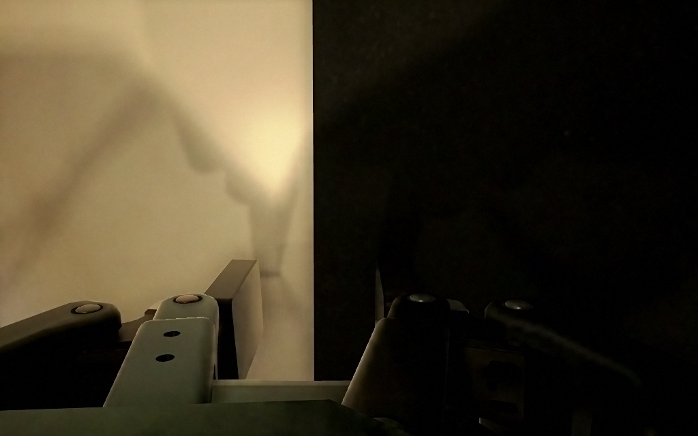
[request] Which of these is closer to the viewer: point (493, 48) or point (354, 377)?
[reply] point (354, 377)
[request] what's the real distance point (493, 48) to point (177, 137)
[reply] about 3.8 inches
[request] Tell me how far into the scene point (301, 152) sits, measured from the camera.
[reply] about 6.4 inches
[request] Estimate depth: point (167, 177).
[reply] about 6.5 inches
